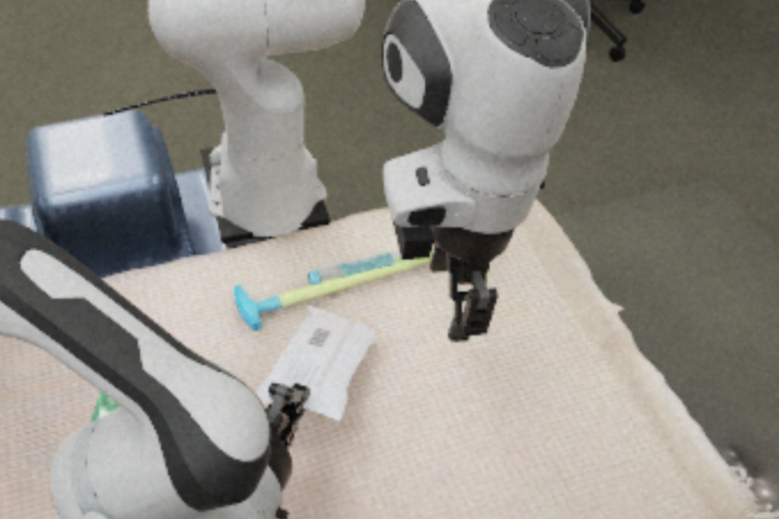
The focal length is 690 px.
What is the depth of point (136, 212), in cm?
111.6
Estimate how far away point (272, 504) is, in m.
0.603
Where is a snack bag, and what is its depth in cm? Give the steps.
Pixel: (336, 352)
Opposite edges: (285, 349), (349, 378)
Size in pixels = √((349 - 285)² + (378 - 349)²) = 70 px
Real size ≈ 8.5 cm
Depth = focal length · real size / size in pixels = 690 · 8.5 / 70 = 83.8 cm
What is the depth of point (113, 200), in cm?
108.4
